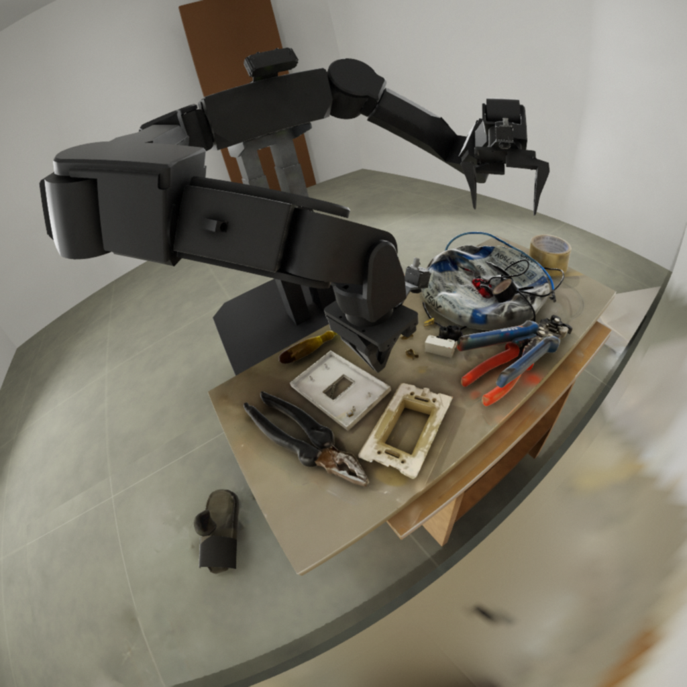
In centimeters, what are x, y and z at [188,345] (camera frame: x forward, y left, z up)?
(148.6, 73.5, -1.1)

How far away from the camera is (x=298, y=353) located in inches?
20.62

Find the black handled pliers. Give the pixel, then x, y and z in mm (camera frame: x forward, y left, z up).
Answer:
[286,441], at (403, 71, -121)

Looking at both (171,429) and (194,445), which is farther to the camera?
(171,429)

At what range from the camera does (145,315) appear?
5.981 feet

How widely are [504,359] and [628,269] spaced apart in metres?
1.582

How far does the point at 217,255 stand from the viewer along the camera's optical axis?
10.86 inches

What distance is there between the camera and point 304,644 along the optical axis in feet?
1.818

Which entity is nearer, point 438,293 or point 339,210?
point 339,210

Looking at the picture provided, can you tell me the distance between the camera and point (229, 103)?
49.9 cm

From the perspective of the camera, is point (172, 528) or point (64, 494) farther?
point (64, 494)

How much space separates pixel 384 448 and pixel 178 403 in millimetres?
1105

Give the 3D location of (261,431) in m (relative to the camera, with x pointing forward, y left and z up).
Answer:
(0.447, 0.113, -0.122)

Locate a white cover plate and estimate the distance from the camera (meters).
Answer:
[316, 374], 0.504 meters

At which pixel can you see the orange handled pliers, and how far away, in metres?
[500, 357], 0.435 metres

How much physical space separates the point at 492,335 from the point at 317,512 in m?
0.315

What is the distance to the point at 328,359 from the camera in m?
0.522

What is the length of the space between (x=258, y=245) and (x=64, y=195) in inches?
8.06

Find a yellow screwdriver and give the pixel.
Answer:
(316,341)

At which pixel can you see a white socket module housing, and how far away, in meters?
[435, 346], 0.481 meters

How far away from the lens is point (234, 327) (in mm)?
1082

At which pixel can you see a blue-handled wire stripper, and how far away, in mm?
(535, 334), 444 mm

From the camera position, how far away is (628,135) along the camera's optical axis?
1.056 metres
